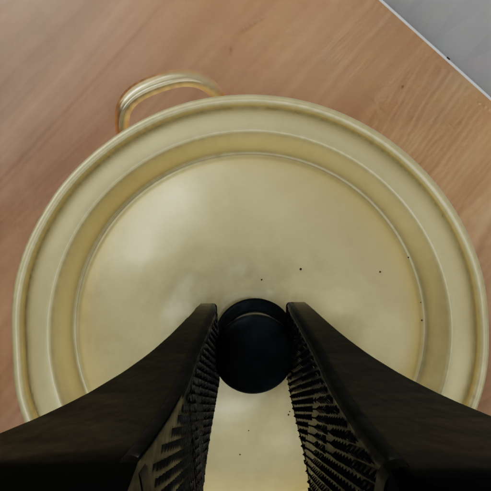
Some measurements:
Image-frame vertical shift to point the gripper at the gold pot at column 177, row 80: Up.
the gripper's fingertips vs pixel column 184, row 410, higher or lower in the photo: Higher.
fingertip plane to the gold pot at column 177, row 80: 5.7 cm.
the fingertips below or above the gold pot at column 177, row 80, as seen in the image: Below.
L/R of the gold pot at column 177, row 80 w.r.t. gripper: Left.
